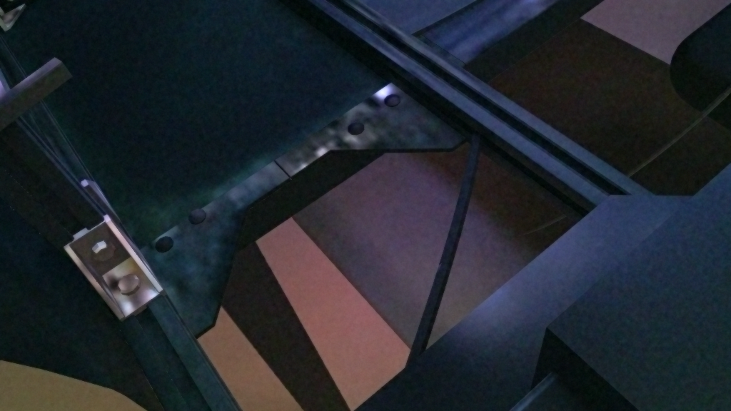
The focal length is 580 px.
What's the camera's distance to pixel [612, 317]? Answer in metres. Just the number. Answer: 0.131
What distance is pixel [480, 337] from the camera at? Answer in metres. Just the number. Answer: 0.192
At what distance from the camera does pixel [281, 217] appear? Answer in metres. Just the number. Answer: 0.293
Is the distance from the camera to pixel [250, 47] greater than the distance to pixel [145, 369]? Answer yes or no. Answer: yes
